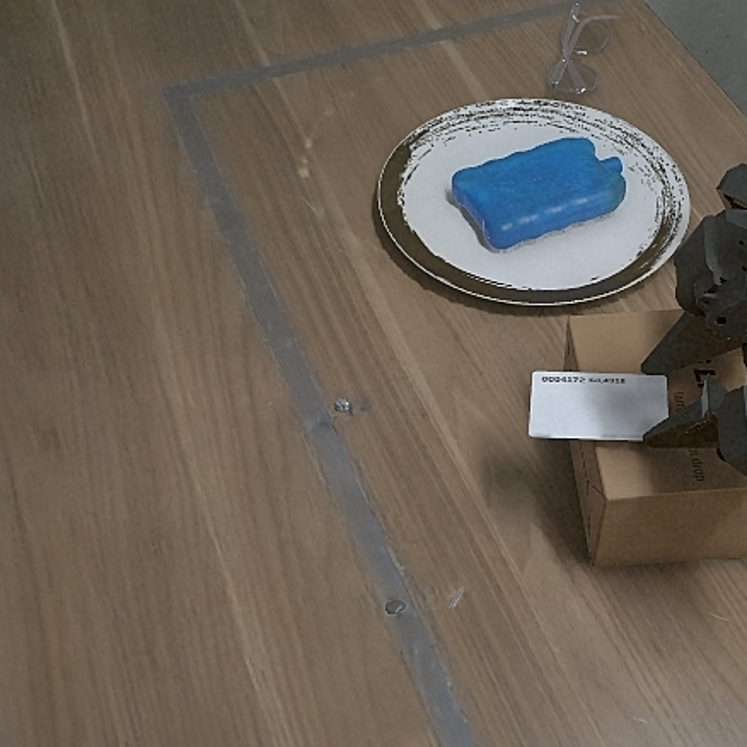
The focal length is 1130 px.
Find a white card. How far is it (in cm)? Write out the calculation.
Location: (592, 406)
Edges: (530, 404), (668, 408)
Span in the image = sqrt((668 - 530)**2 + (408 - 404)**2) = 138 px
Physical span ~ 8.6 cm
Distance from the camera = focal length * physical span / span in the image = 1130 * 8.6 / 138 = 70.4 cm
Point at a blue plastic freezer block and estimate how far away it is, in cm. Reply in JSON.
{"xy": [539, 185], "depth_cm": 93.6}
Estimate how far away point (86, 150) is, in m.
0.99
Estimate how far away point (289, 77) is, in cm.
106.5
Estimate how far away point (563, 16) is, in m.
1.15
